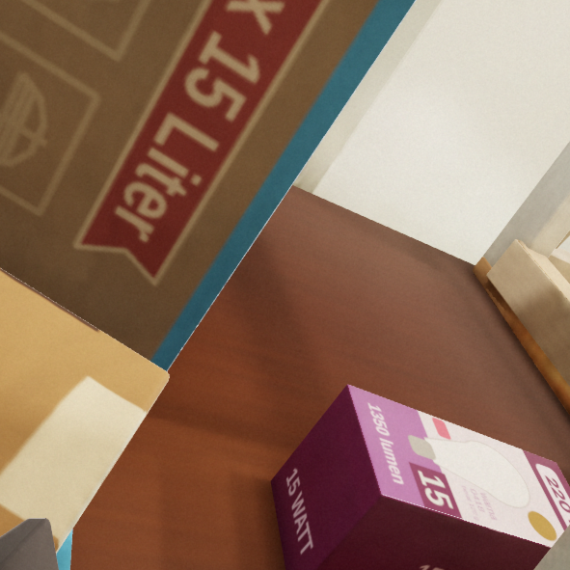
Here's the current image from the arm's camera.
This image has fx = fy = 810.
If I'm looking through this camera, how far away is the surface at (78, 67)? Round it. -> ~12in
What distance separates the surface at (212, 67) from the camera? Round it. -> ~12in
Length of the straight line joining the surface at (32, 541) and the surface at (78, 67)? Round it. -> ~10in
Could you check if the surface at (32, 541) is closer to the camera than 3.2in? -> no
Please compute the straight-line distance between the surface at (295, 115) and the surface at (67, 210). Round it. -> ~4in
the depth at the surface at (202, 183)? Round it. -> ~13in
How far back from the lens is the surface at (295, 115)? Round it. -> ~12in
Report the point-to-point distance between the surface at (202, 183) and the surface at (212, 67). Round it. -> ~2in
